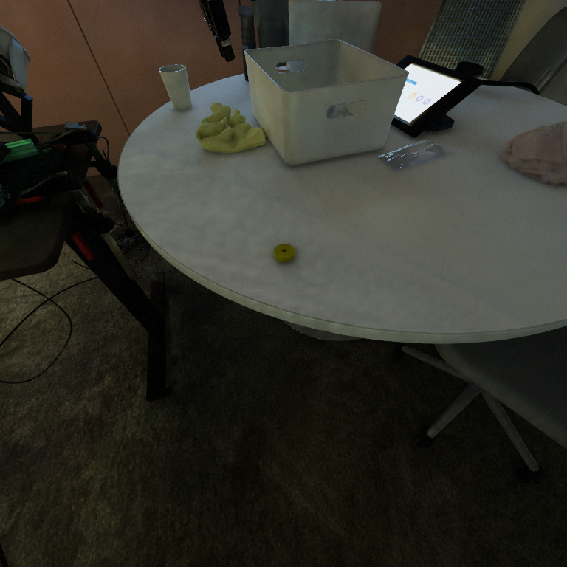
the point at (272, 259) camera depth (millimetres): 458
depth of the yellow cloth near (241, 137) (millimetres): 706
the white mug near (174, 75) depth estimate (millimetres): 803
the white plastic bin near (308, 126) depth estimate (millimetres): 574
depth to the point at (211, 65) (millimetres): 1712
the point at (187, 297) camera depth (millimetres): 1296
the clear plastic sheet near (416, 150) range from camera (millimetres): 672
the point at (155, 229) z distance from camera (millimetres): 512
